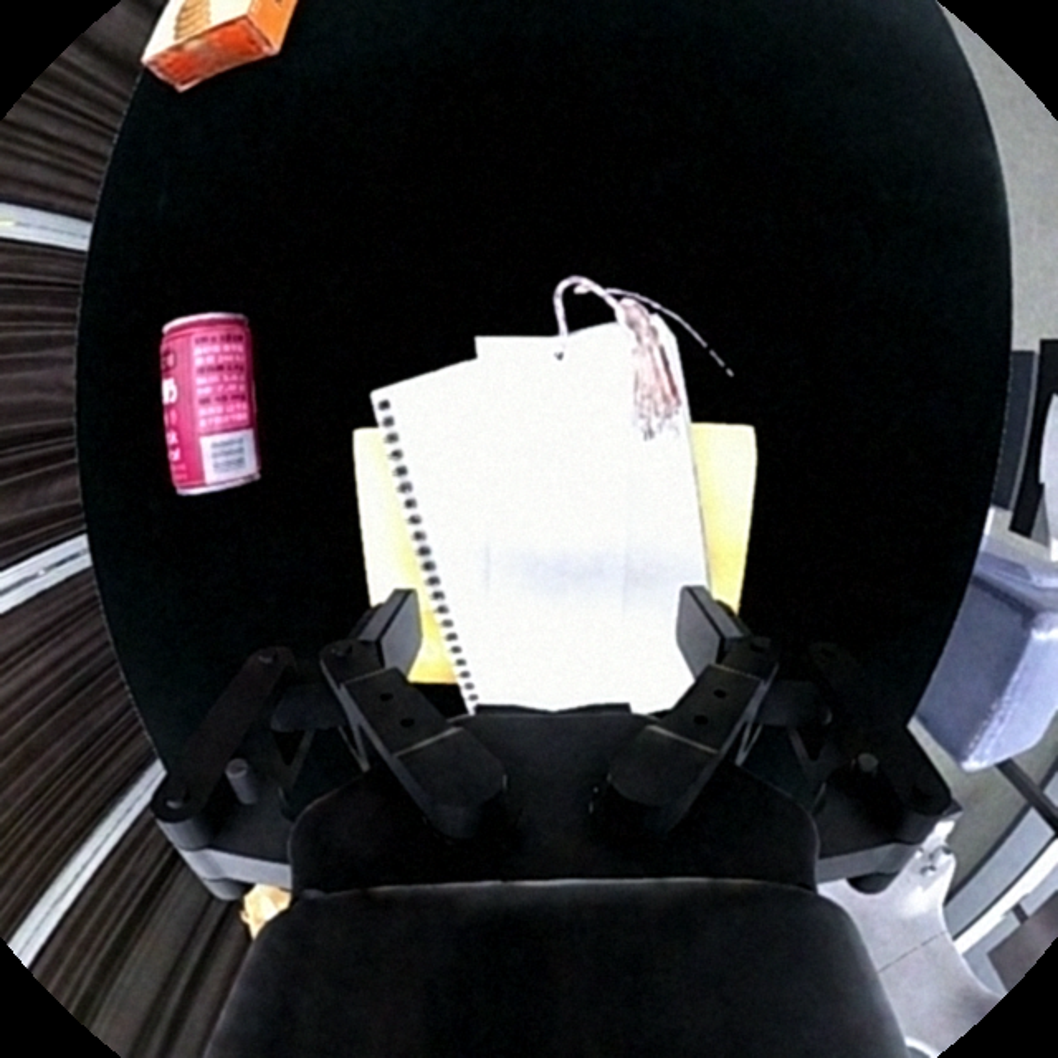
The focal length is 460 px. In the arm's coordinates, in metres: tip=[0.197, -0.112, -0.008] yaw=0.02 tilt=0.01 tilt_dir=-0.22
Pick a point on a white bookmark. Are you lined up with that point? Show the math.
White bookmark: at (536, 407)
Where the gripper would land: (546, 539)
Error right in the picture ≈ -0.004 m
Error up in the picture ≈ 0.063 m
Picture right, in the arm's axes = (cos(yaw), sin(yaw)) = (cos(0.02), sin(0.02)) = (1.000, 0.020)
Picture up, in the arm's axes = (-sin(yaw), cos(yaw)) = (-0.020, 1.000)
Move = error right × picture right + error up × picture up = -0.004 × (1.000, 0.020) + 0.063 × (-0.020, 1.000) = (-0.005, 0.063) m
Goal = tip + move = (0.197, -0.112) + (-0.005, 0.063) = (0.192, -0.049) m
Distance to move = √((-0.005)² + 0.063²) = 0.063 m
Lined up (within 0.02 m)? 0.063 ≥ 0.02, so no
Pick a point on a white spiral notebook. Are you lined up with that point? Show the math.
White spiral notebook: at (435, 435)
Where the gripper would land: (546, 539)
Error right in the picture ≈ -0.051 m
Error up in the picture ≈ 0.052 m
Picture right, in the arm's axes = (cos(yaw), sin(yaw)) = (cos(0.02), sin(0.02)) = (1.000, 0.020)
Picture up, in the arm's axes = (-sin(yaw), cos(yaw)) = (-0.020, 1.000)
Move = error right × picture right + error up × picture up = -0.051 × (1.000, 0.020) + 0.052 × (-0.020, 1.000) = (-0.052, 0.051) m
Goal = tip + move = (0.197, -0.112) + (-0.052, 0.051) = (0.145, -0.061) m
Distance to move = √((-0.052)² + 0.051²) = 0.073 m
Lined up (within 0.02 m)? 0.073 ≥ 0.02, so no
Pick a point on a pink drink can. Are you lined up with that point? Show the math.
Pink drink can: at (220, 386)
Where the gripper would land: (546, 539)
Error right in the picture ≈ -0.154 m
Error up in the picture ≈ 0.086 m
Picture right, in the arm's axes = (cos(yaw), sin(yaw)) = (cos(0.02), sin(0.02)) = (1.000, 0.020)
Picture up, in the arm's axes = (-sin(yaw), cos(yaw)) = (-0.020, 1.000)
Move = error right × picture right + error up × picture up = -0.154 × (1.000, 0.020) + 0.086 × (-0.020, 1.000) = (-0.156, 0.083) m
Goal = tip + move = (0.197, -0.112) + (-0.156, 0.083) = (0.041, -0.029) m
Distance to move = √((-0.156)² + 0.083²) = 0.177 m
Lined up (within 0.02 m)? 0.177 ≥ 0.02, so no
